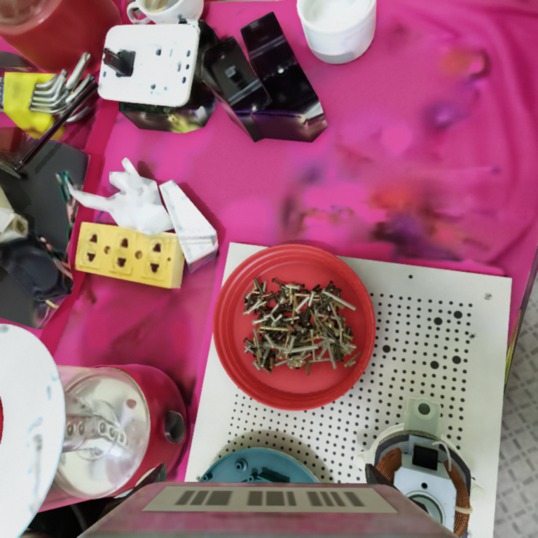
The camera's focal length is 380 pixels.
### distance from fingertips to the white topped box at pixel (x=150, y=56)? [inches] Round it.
17

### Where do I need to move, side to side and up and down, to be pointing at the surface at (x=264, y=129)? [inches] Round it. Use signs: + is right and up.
(0, 8)

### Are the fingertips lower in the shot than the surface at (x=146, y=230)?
yes

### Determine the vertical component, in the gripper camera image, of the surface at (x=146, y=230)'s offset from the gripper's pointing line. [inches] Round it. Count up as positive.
4

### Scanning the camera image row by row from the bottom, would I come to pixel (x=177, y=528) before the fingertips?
yes

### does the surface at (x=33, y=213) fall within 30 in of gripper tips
yes

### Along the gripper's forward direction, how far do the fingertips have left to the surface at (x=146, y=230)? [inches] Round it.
9

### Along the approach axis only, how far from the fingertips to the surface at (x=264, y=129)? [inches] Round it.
9

